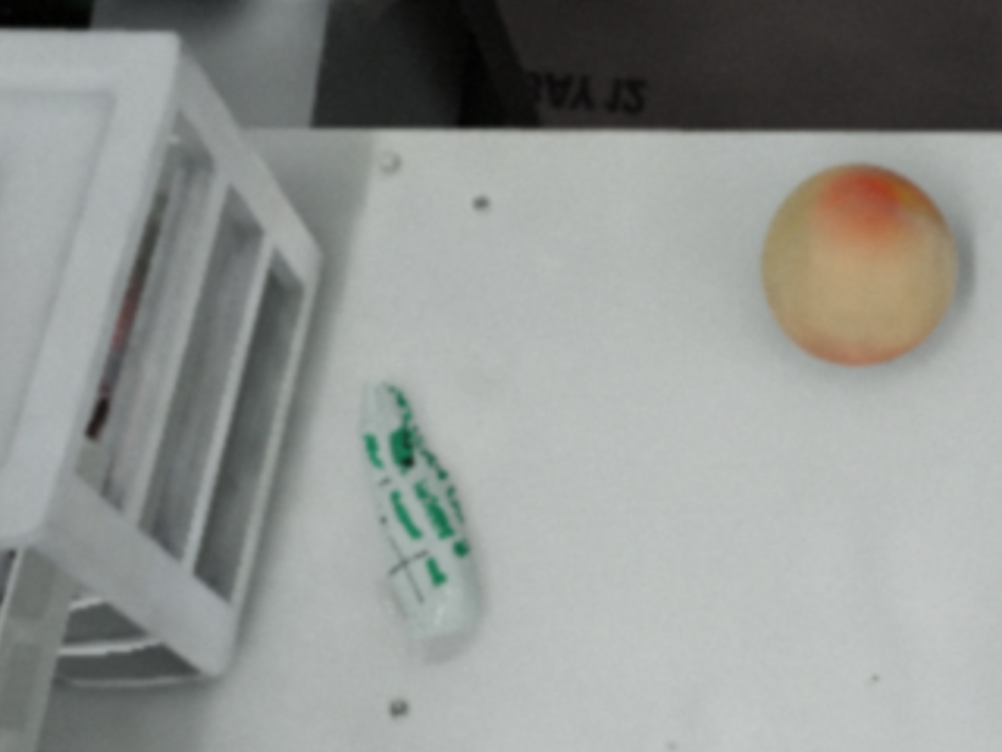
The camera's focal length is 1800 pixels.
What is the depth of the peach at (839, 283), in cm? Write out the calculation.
True size ≈ 7.8 cm
Endpoints: (786, 337), (929, 194)
Apparent size = √((929 − 786)² + (337 − 194)²) = 202 px
Distance from the camera = focal length × true size / apparent size = 1800 × 7.8 / 202 = 69.5 cm
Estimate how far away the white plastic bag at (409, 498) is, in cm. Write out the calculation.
True size ≈ 11.8 cm
Endpoints: (385, 377), (441, 657)
Apparent size = √((441 − 385)² + (657 − 377)²) = 286 px
Distance from the camera = focal length × true size / apparent size = 1800 × 11.8 / 286 = 74.3 cm
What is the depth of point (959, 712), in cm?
64.9
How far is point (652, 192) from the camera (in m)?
0.780
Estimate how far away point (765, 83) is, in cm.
151.3
